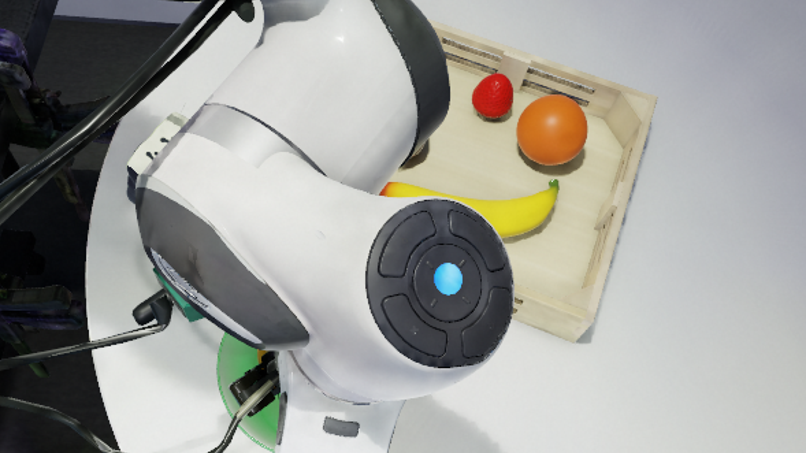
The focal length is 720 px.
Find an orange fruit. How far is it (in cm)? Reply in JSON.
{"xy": [561, 123], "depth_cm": 70.8}
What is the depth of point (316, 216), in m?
0.293
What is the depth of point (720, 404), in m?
0.660
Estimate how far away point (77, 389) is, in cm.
140.5
